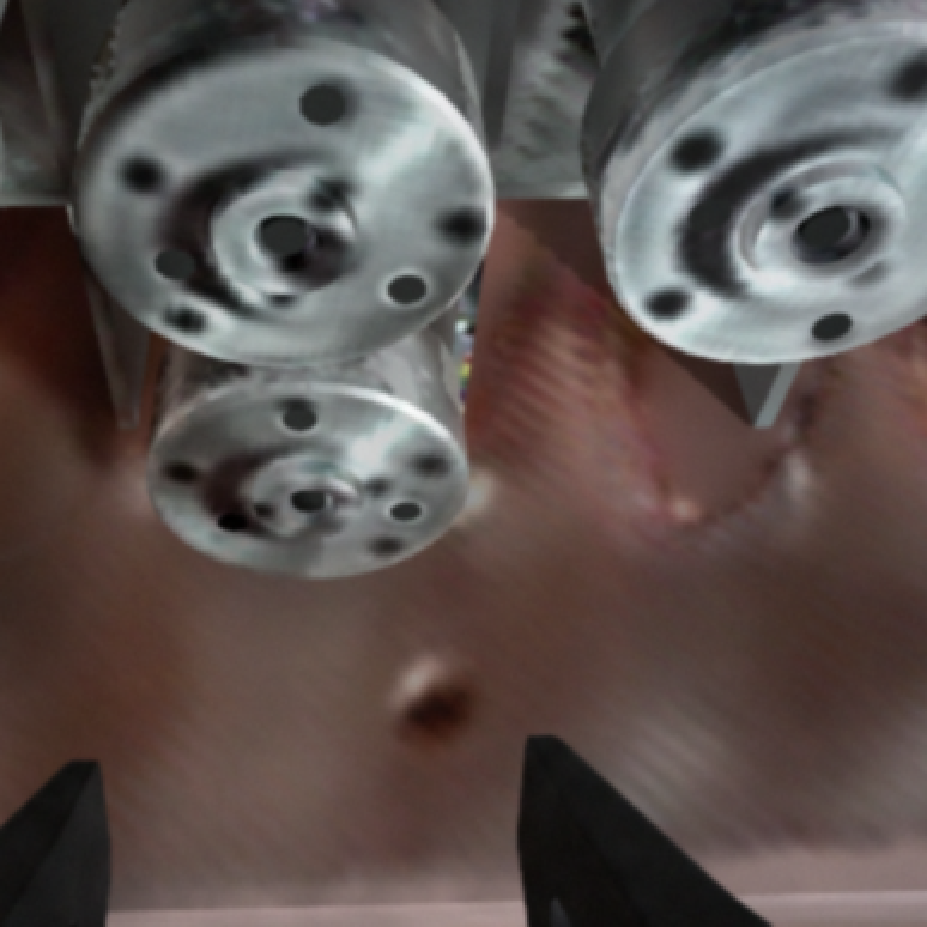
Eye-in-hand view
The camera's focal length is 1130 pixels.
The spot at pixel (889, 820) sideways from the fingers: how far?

Something like 6.8 cm right.

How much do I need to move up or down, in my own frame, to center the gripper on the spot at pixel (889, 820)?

Should be 2.0 cm down.

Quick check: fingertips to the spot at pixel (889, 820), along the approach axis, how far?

I'd say 1.5 cm.

